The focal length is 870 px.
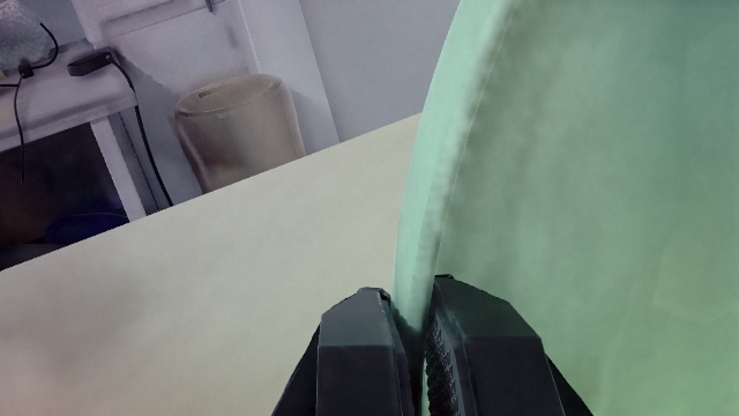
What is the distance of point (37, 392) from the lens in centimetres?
53.0

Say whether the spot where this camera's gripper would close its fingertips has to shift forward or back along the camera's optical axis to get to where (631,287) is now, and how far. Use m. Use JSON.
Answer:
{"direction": "forward", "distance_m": 0.038}

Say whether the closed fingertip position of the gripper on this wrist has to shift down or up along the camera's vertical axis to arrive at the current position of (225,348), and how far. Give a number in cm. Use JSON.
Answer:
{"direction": "down", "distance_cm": 7.0}

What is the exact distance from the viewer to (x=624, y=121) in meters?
0.129

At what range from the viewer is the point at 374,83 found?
1717 millimetres

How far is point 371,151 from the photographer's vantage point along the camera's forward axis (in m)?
0.751

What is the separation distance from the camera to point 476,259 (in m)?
0.122

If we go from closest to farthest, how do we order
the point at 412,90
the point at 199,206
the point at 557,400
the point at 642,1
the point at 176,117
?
the point at 557,400, the point at 642,1, the point at 199,206, the point at 412,90, the point at 176,117

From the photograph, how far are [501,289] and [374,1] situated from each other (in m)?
1.465

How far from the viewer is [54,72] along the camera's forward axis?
6.194 ft

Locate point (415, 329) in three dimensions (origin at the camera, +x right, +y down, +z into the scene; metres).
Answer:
(0.005, 0.013, 0.090)

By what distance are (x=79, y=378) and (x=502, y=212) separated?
46.6 cm

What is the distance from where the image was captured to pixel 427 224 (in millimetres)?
86

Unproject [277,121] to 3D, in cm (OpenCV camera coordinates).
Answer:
(-19.4, -18.2, 183.9)

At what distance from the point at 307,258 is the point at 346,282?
5.4cm

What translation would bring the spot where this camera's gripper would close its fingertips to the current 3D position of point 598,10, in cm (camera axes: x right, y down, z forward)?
(2.7, -4.1, 1.2)

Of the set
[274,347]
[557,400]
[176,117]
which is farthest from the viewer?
[176,117]

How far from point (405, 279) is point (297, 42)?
78.12 inches

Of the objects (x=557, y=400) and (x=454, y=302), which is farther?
(x=454, y=302)

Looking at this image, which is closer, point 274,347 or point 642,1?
point 642,1

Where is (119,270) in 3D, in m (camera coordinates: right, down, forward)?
(-0.189, 0.048, 0.659)

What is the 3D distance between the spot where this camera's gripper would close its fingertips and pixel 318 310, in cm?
43.3

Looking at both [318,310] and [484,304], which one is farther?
[318,310]

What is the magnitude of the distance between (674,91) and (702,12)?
0.012 meters

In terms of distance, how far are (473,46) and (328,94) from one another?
200.5cm

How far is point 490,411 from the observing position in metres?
0.065

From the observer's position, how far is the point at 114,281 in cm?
64.5
